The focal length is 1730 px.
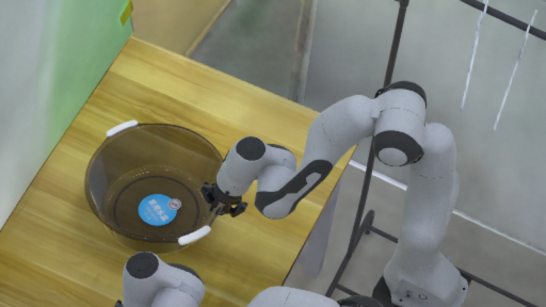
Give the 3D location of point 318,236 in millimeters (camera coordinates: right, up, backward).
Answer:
(136, -249, -5208)

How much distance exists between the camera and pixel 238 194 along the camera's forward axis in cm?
432.7

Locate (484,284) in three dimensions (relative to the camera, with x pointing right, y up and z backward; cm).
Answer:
(64.2, -39.6, -524.6)

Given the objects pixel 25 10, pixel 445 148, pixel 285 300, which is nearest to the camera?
pixel 285 300

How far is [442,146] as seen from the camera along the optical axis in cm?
403.4

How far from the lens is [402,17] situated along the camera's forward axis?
434.8 cm

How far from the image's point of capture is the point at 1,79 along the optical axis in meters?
4.30

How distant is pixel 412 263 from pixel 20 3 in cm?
118.2

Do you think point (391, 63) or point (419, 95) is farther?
point (391, 63)

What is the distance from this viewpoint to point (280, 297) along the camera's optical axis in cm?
362.4

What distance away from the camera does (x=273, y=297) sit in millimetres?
3629

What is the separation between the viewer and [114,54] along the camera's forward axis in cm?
490.2

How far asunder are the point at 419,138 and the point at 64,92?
3.724ft

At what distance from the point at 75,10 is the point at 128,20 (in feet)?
1.16

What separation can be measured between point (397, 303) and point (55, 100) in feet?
3.48

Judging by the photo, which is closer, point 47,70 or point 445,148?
point 445,148

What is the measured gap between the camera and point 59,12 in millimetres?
4501
